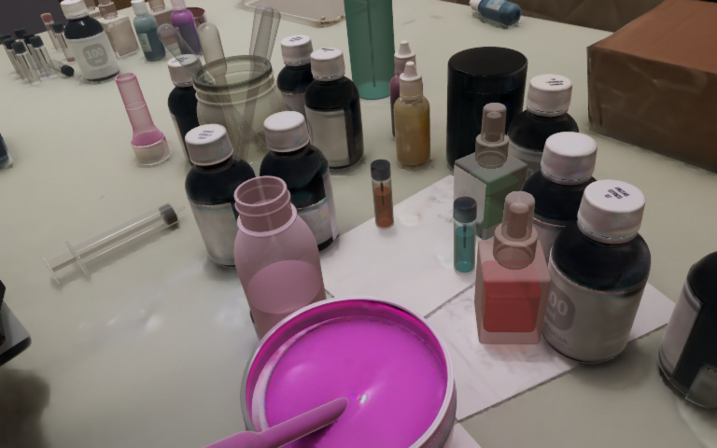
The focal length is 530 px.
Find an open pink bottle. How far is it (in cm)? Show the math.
Location: (275, 262)
Endpoints: (235, 266), (316, 242)
Size in the image = √((316 − 235)² + (266 − 242)²) = 84 px
Physical size ≈ 4.5 cm
Depth = focal length × physical size / size in the image = 530 × 4.5 / 84 = 28.4 cm
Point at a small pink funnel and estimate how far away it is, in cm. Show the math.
Location: (130, 83)
Endpoints: (118, 75), (150, 144)
Size in the image = √((150 − 118)² + (144 − 75)²) = 76 px
Physical size ≈ 6.8 cm
Depth = focal length × physical size / size in the image = 530 × 6.8 / 76 = 47.4 cm
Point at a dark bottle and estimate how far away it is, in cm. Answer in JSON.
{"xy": [595, 308], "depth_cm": 26.7}
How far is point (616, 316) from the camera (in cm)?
27.0
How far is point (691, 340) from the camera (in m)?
0.257
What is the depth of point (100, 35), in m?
0.686
